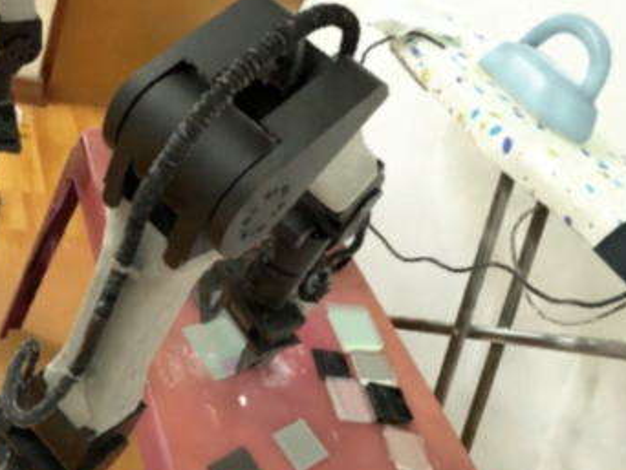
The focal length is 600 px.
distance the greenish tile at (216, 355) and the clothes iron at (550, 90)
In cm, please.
66.2 centimeters
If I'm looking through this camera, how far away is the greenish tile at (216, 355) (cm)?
66.3 centimeters
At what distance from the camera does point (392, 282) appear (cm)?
168.9 centimeters
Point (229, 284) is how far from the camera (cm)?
61.5 centimeters
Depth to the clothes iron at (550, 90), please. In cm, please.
98.1 centimeters
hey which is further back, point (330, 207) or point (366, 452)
Point (366, 452)
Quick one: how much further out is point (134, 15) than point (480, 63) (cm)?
84.8 centimeters
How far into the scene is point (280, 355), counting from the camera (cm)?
78.4 centimeters
